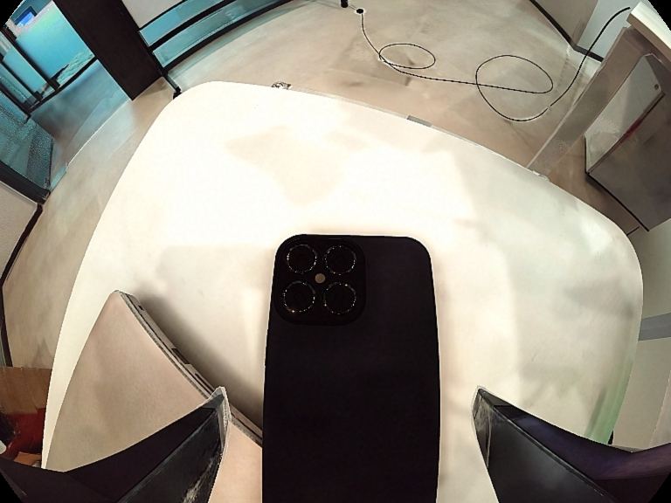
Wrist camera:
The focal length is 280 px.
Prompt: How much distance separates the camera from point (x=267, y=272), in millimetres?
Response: ~155 mm.

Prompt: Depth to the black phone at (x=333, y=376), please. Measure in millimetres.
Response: ~112 mm.

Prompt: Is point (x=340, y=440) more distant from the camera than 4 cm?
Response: Yep.

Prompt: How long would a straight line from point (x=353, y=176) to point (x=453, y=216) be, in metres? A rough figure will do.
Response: ~0.07 m.

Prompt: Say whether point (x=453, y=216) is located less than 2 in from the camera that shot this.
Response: Nope.

